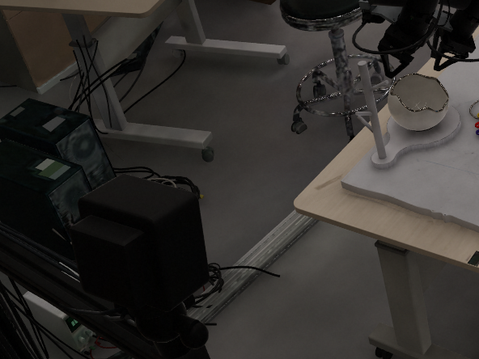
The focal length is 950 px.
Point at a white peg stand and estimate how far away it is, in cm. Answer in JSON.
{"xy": [396, 145], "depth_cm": 209.2}
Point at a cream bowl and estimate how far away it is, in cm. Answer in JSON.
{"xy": [424, 98], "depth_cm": 215.9}
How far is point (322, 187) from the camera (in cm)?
209.4
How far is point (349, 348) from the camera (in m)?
2.555
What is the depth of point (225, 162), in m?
3.301
